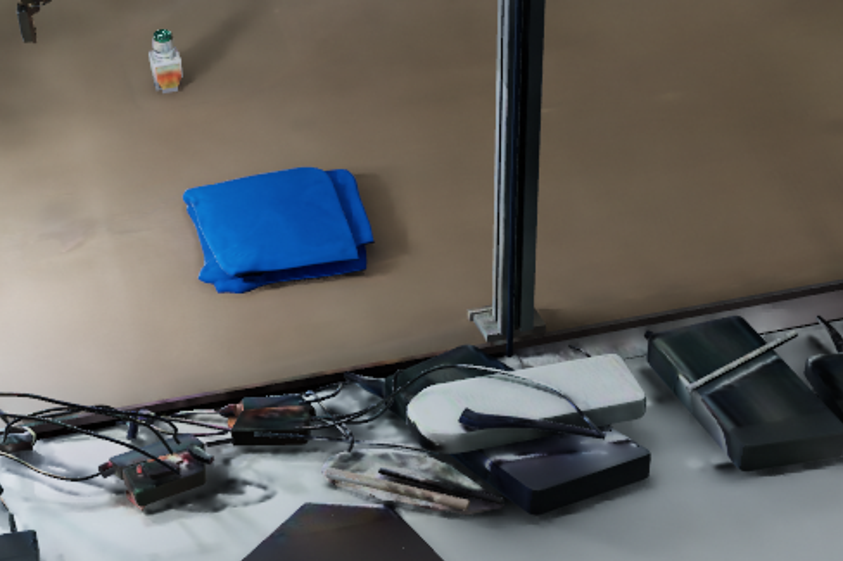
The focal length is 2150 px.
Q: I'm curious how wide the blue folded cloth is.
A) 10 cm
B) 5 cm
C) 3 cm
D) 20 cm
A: D
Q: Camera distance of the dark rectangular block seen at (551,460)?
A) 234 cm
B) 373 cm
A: A
